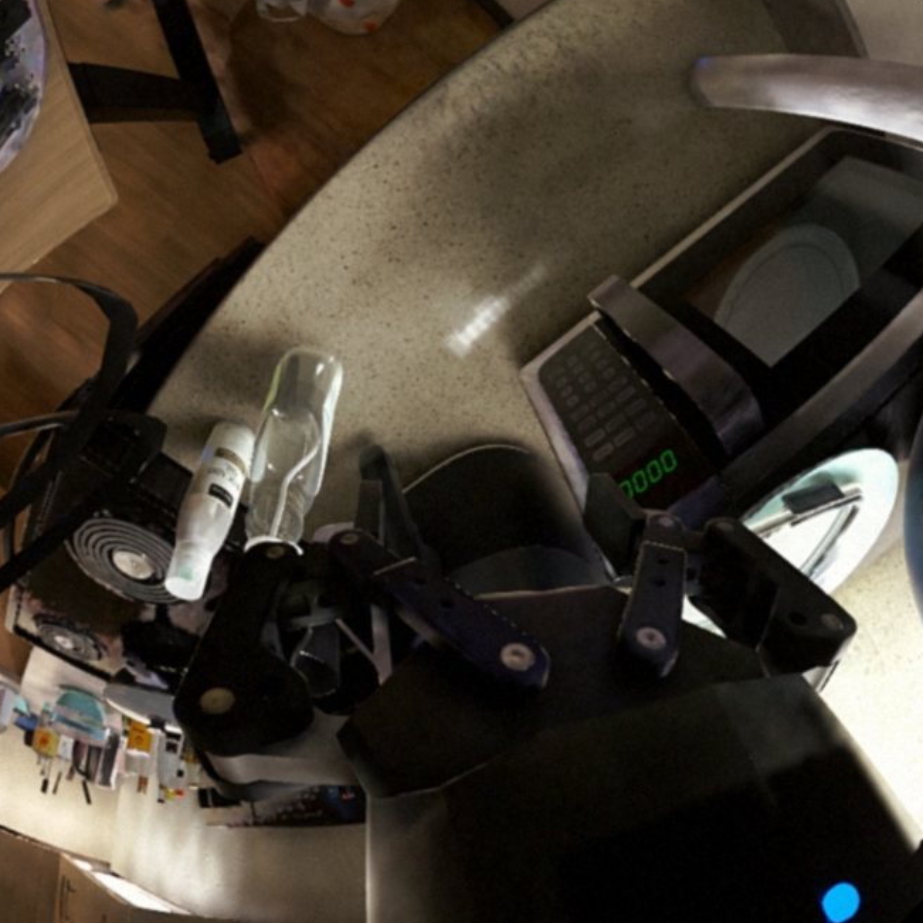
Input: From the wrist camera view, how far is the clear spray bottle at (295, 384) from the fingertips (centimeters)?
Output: 24.3
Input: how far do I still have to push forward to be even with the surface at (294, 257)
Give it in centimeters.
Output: 27.4
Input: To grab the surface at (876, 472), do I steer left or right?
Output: right
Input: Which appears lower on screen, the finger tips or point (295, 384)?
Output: the finger tips
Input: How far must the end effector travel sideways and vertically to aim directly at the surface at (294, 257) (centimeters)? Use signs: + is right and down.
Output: -12.6, -10.8
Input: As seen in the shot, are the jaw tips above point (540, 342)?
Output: no
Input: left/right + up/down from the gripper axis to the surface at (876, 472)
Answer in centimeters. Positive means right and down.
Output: 29.0, 1.5
